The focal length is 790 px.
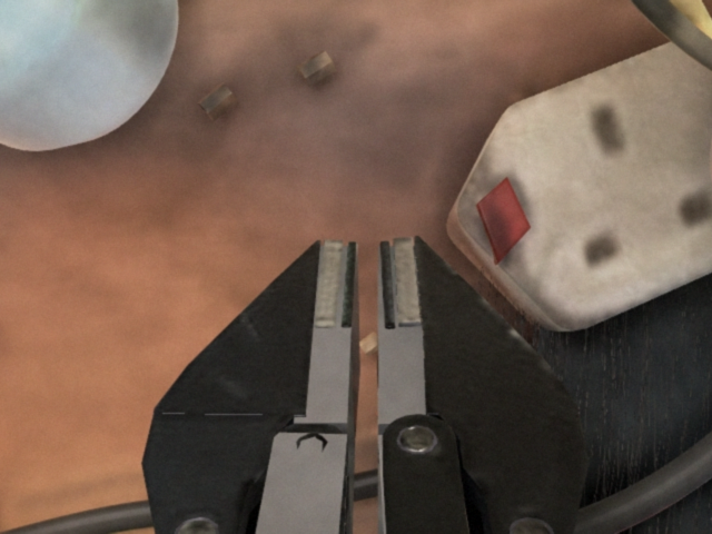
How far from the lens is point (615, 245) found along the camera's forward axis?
16.2 cm

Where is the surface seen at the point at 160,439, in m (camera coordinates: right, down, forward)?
(-0.021, 0.019, 0.087)

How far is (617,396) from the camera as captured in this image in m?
0.17

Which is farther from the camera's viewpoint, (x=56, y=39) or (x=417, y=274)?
(x=56, y=39)

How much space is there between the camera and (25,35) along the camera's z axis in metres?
0.13

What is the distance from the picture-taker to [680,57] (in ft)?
0.54

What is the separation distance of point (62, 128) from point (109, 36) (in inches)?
0.87

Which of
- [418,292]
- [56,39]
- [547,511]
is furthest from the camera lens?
[56,39]

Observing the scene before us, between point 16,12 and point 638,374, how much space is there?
0.14 m

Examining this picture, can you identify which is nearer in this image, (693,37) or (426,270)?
(693,37)

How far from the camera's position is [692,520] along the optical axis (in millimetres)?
166

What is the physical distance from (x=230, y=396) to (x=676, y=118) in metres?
0.12

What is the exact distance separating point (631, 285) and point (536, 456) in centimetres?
8.7

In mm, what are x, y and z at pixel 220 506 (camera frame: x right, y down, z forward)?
(-14, 24, 79)

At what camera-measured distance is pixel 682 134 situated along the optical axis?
0.16m

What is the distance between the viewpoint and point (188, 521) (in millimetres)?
78

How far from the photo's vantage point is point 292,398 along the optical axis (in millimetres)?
91
